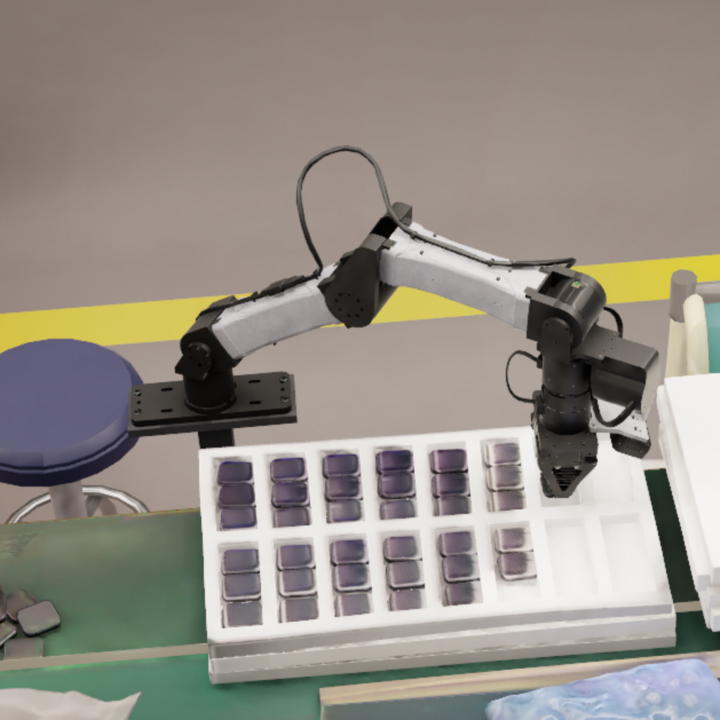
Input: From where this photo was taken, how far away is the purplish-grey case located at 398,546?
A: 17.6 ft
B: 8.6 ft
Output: B
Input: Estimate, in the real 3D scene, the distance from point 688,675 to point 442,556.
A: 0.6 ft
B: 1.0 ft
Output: B
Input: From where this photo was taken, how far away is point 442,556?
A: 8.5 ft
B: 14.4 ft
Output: A
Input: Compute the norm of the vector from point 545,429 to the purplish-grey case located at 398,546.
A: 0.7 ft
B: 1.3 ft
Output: A
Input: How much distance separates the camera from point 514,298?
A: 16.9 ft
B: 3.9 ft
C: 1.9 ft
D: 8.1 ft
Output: D
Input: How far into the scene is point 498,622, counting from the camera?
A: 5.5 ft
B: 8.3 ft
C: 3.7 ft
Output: B
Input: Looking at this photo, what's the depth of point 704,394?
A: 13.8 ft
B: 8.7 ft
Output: B
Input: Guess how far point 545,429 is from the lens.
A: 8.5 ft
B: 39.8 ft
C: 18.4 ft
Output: A
